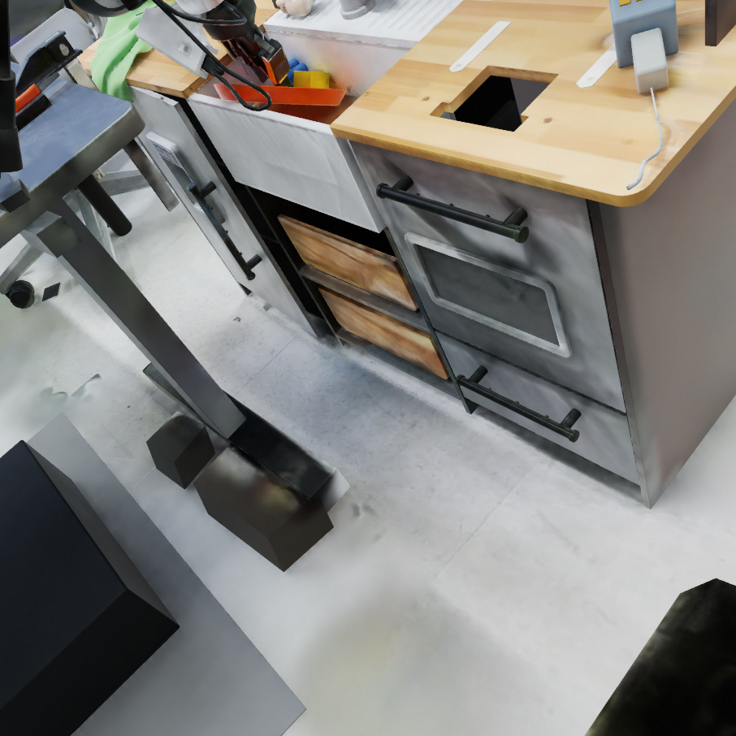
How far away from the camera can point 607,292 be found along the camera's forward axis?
0.74m

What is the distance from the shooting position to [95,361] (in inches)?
69.67

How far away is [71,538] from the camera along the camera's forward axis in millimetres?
1203

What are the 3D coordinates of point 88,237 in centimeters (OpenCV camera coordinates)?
(-37.9, -17.6, 103.1)

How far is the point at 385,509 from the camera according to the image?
3.943ft

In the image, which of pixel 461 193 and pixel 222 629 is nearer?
pixel 461 193

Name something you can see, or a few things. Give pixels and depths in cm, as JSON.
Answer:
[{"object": "cabinet door", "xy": [170, 136], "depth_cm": 123.8}, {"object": "orange bowl", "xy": [276, 98], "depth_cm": 99.7}]

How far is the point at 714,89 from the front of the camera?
25.92 inches

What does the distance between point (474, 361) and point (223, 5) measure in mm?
568

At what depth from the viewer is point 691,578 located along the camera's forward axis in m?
0.96

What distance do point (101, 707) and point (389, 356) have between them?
74.9cm

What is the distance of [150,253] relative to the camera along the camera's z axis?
199.6cm

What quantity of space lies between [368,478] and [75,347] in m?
0.95

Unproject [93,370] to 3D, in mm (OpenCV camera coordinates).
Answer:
(-637, 8, 1749)

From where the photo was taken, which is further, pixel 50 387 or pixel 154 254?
pixel 154 254

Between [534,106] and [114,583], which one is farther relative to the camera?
[114,583]

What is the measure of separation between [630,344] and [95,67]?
0.97 m

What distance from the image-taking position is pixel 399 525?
1173 mm
